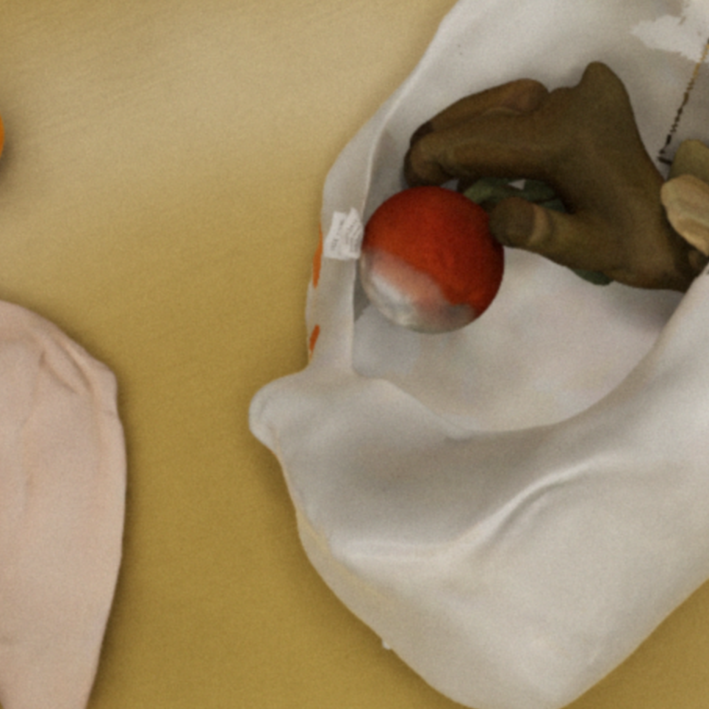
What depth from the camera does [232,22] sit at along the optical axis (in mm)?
756

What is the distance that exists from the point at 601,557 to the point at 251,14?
416 mm

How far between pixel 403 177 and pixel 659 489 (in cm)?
24.7

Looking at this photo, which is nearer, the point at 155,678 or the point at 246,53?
the point at 155,678

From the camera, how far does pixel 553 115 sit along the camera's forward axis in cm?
62.0

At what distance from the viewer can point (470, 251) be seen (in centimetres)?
61.2

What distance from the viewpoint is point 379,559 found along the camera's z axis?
526 millimetres

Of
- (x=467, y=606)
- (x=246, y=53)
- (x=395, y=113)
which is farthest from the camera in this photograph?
(x=246, y=53)

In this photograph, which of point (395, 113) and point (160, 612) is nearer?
point (395, 113)

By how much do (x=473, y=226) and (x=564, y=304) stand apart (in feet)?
0.31

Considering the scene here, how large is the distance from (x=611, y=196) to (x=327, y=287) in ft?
0.55

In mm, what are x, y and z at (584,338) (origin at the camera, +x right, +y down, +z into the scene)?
(132, -9, 675)

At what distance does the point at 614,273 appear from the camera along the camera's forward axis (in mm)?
637

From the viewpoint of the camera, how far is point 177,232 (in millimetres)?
740

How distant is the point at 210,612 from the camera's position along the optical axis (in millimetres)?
696

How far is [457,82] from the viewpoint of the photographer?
0.66 meters

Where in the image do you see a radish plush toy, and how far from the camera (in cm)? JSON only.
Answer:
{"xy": [443, 279], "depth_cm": 60.9}

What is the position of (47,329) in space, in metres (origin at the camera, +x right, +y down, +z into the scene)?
(-0.184, -0.015, 0.727)
